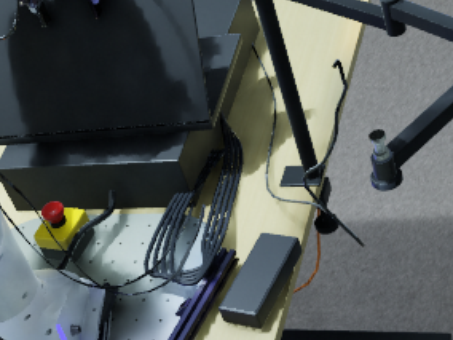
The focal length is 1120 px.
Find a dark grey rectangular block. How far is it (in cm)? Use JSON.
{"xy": [249, 307], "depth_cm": 161.0}
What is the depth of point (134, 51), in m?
1.789
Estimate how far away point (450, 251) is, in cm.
305.1
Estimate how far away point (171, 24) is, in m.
1.748
